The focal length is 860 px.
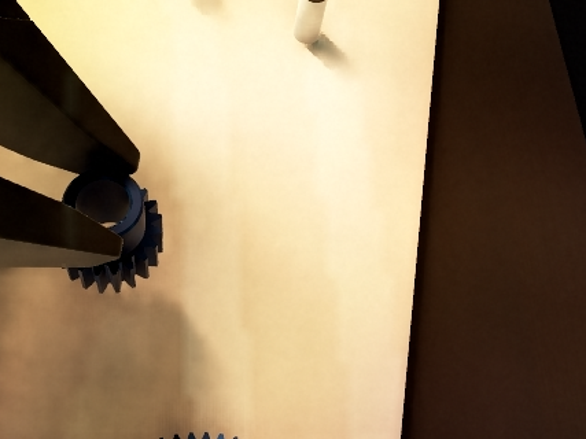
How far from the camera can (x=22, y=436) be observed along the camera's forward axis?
0.626ft

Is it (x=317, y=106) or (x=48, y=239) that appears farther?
(x=317, y=106)

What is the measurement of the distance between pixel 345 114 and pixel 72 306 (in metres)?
0.09

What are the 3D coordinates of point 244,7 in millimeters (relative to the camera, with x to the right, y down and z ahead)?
(-14, -61, 248)

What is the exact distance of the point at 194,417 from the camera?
19.7 cm

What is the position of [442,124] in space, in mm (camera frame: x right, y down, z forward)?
(43, -28, 247)

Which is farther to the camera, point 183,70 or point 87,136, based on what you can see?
point 183,70

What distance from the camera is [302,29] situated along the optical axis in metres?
0.24

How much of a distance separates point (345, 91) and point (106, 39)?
0.07 metres

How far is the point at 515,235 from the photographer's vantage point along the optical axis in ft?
0.77

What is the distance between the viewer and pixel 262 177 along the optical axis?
0.23m

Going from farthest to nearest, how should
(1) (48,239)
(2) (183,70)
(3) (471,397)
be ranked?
(2) (183,70) → (3) (471,397) → (1) (48,239)

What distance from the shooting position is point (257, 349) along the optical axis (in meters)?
0.21

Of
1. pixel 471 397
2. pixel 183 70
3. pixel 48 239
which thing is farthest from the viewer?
pixel 183 70

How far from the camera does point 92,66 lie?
23.4 cm

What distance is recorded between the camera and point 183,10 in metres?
0.24

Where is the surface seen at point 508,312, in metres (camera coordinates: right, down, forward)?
(0.057, 0.024, 0.224)

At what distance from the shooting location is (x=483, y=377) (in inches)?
8.50

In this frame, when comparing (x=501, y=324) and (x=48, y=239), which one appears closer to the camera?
(x=48, y=239)

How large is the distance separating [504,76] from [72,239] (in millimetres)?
155

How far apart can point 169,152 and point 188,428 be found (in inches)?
2.84

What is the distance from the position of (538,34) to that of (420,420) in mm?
129

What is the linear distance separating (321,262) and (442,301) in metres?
0.03
